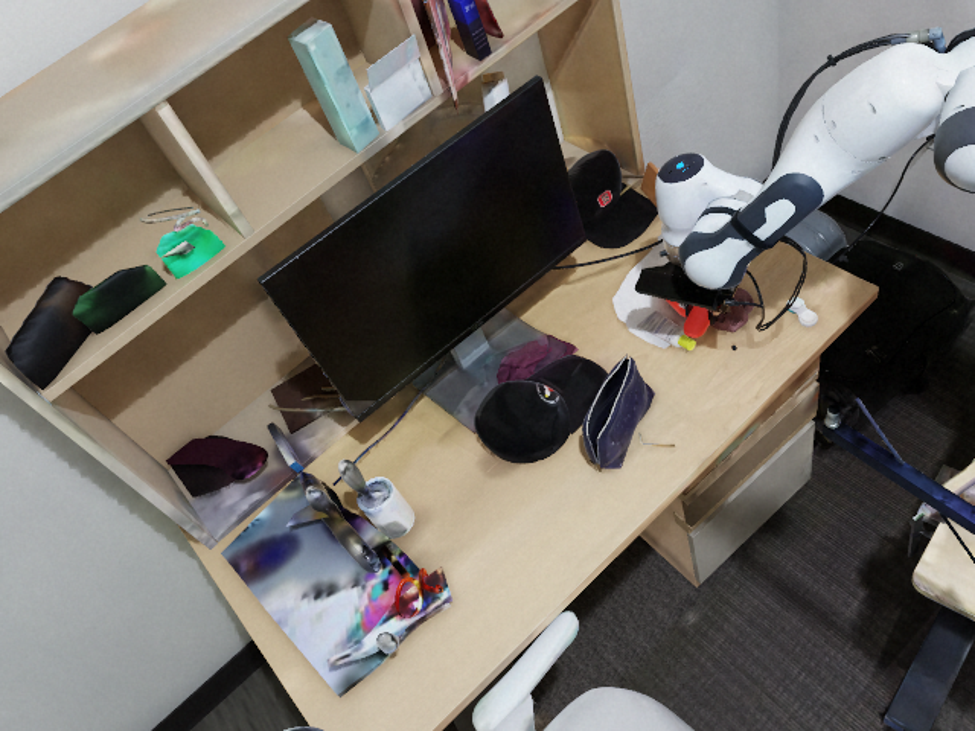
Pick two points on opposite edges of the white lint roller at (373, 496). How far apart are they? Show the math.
Actual size ≈ 6.7 cm
Edge pixels: (360, 508), (391, 482)
Size in pixels = sqrt((391 - 360)^2 + (508 - 482)^2) = 40 px
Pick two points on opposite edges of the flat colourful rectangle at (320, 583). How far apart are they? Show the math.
Actual size ≈ 22.8 cm
Edge pixels: (275, 622), (381, 533)
Size in pixels = sqrt((381 - 275)^2 + (622 - 533)^2) = 138 px
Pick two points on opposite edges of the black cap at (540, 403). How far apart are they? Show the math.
Actual size ≈ 13.8 cm
Edge pixels: (518, 380), (572, 435)
Size in pixels = sqrt((572 - 518)^2 + (435 - 380)^2) = 77 px
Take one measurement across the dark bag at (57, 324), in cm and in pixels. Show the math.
Actual size ≈ 15.4 cm
Edge pixels: (24, 375), (85, 284)
Size in pixels = sqrt((85 - 24)^2 + (375 - 284)^2) = 110 px
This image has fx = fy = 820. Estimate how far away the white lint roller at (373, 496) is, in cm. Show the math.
Depth = focal length * actual size / size in pixels = 820 * 6.7 / 40 = 137.3 cm
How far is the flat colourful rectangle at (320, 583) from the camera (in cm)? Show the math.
Depth = focal length * actual size / size in pixels = 820 * 22.8 / 138 = 135.5 cm
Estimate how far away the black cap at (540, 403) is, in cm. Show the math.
Depth = focal length * actual size / size in pixels = 820 * 13.8 / 77 = 147.0 cm
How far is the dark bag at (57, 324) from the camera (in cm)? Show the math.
Depth = focal length * actual size / size in pixels = 820 * 15.4 / 110 = 114.8 cm
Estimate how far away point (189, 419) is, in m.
1.632
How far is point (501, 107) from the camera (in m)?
1.251
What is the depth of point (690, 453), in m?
1.393
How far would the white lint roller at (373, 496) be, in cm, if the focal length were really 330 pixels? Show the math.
Depth = focal length * actual size / size in pixels = 330 * 6.7 / 40 = 55.3 cm
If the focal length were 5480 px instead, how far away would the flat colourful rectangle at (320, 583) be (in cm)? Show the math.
Depth = focal length * actual size / size in pixels = 5480 * 22.8 / 138 = 905.4 cm
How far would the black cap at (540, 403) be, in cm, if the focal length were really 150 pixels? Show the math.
Depth = focal length * actual size / size in pixels = 150 * 13.8 / 77 = 26.9 cm
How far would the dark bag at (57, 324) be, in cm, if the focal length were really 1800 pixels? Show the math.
Depth = focal length * actual size / size in pixels = 1800 * 15.4 / 110 = 252.0 cm
